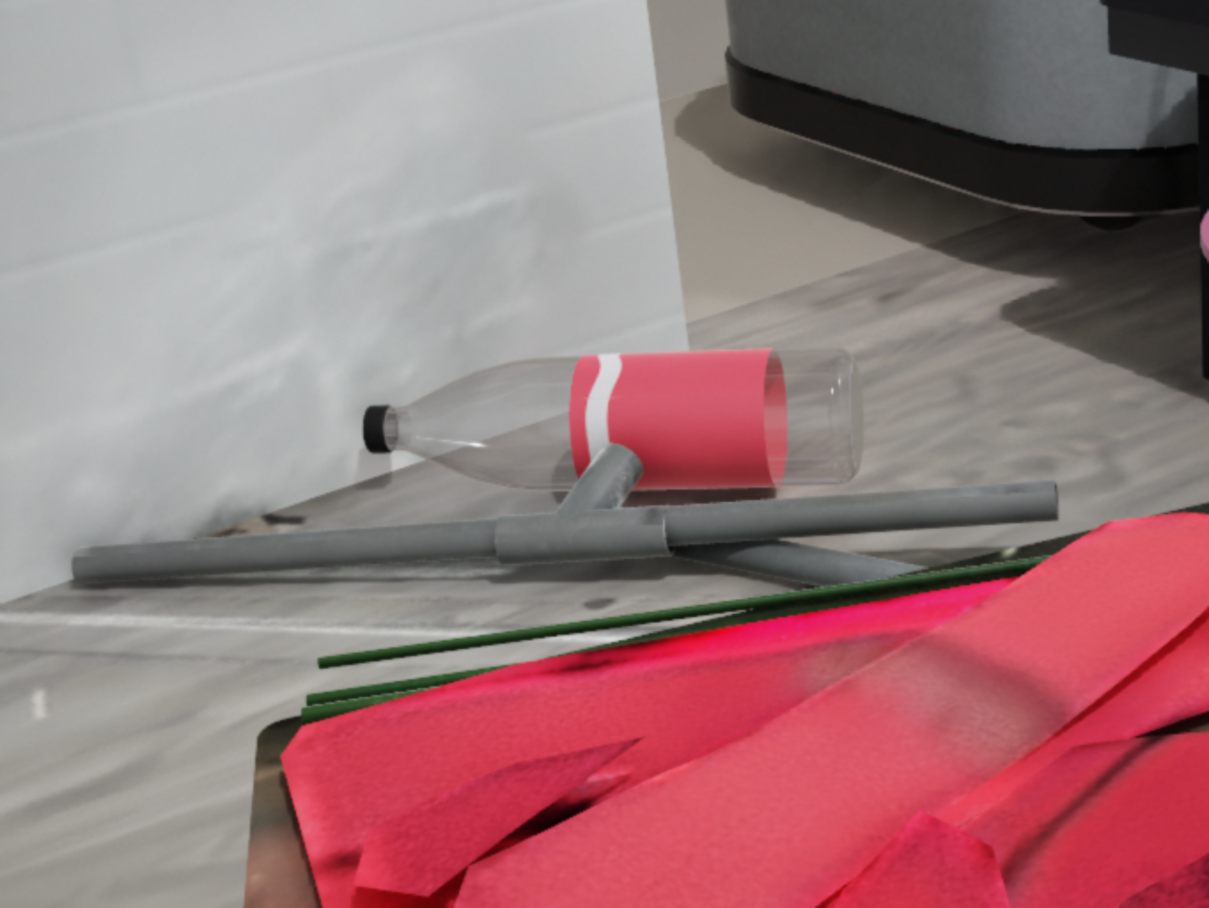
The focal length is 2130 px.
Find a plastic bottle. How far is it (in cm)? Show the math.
Location: (550, 437)
Edge pixels: (383, 428), (863, 414)
Apparent size = √((863 − 383)² + (428 − 414)²) = 480 px
True size ≈ 30.5 cm
Depth = focal length × true size / apparent size = 2130 × 30.5 / 480 = 135.3 cm
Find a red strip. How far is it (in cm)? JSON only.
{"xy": [940, 733], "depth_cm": 59.1}
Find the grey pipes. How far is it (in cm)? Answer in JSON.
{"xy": [559, 538], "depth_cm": 120.8}
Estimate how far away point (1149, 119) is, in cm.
148.4
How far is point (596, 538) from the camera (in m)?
1.204
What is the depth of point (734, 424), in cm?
126.2
